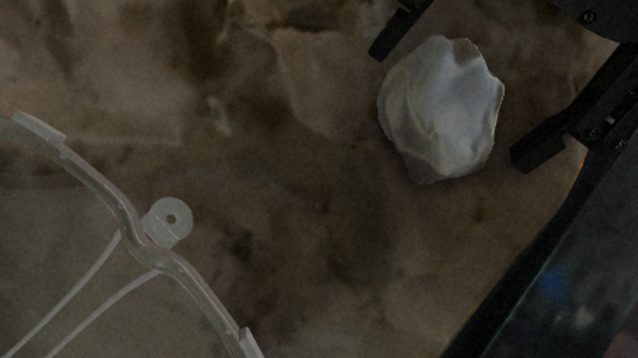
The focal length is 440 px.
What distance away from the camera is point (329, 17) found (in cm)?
21.5

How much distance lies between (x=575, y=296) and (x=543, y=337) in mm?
25

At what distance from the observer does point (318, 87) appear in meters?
0.209

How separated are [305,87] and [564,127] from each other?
10.6 centimetres

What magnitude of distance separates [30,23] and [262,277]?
6.40 inches

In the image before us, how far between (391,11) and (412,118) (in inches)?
2.52

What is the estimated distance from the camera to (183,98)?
0.658ft

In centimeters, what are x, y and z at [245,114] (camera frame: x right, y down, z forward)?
(-3.6, -3.1, 20.4)

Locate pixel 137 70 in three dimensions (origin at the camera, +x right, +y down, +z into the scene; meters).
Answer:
(-0.087, -0.052, 0.199)

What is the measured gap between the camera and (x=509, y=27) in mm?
224

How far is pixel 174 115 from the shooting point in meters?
0.199

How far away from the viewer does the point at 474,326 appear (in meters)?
0.224

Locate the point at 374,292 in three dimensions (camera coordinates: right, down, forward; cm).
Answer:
(2.4, 5.3, 21.5)

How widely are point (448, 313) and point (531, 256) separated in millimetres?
49

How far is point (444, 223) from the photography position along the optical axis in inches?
8.27

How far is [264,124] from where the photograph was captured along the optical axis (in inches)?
8.07

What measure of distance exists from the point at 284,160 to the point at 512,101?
109mm

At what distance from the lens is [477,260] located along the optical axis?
213mm
